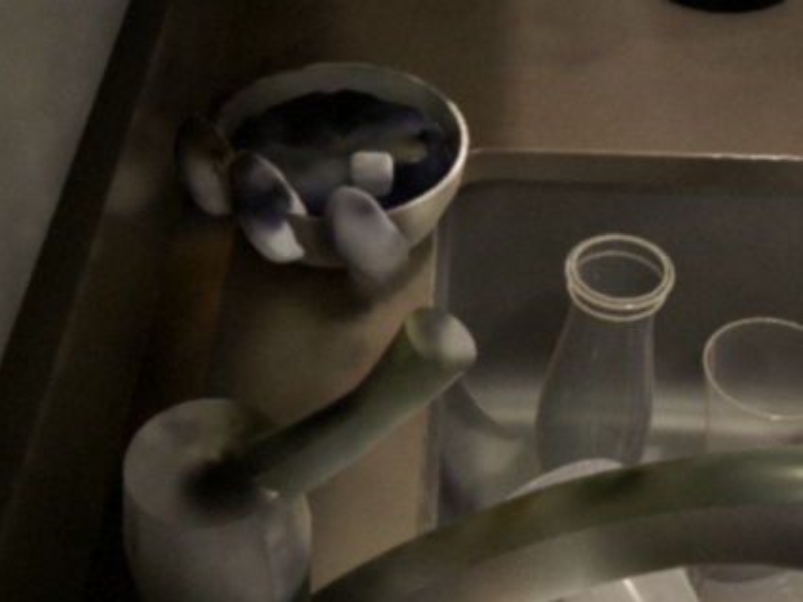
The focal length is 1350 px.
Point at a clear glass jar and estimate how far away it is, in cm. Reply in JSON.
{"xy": [600, 321], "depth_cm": 70.7}
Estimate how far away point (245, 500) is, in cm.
34.3
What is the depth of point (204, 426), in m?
0.356
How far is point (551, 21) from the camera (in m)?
0.811
